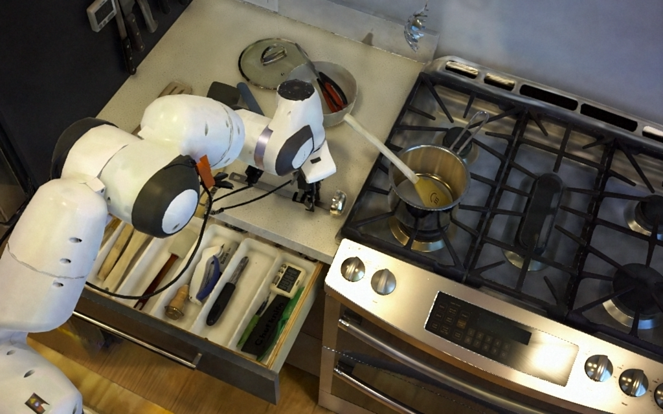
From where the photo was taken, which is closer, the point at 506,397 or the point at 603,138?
the point at 506,397

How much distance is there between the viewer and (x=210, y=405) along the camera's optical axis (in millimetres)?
2272

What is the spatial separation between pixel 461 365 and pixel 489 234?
0.32 meters

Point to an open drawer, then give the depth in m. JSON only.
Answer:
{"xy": [265, 383], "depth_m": 1.468}

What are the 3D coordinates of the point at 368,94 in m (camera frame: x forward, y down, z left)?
(1.808, -0.284, -0.092)

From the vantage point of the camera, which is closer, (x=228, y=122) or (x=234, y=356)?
(x=228, y=122)

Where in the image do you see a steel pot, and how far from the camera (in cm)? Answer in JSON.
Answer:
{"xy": [458, 178], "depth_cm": 154.7}

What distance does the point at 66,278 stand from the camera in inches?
36.20

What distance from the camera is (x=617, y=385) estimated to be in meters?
1.41

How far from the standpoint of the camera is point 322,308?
1828 mm

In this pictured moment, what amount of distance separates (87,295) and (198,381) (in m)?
0.88

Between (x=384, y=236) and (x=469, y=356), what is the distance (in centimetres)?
32.8

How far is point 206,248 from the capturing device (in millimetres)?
1697

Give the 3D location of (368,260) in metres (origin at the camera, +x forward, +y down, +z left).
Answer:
(1.517, 0.112, -0.077)

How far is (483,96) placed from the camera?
1.76 m

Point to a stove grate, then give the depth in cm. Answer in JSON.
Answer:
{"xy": [576, 322], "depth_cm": 144.6}

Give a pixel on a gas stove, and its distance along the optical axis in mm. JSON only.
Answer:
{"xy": [449, 273], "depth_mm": 1496}

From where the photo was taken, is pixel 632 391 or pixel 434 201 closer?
pixel 632 391

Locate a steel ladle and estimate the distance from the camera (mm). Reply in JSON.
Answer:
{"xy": [335, 207], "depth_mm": 1558}

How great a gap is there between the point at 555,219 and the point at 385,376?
0.59 meters

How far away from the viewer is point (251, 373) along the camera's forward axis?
1.45 meters

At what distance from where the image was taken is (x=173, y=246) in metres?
1.71
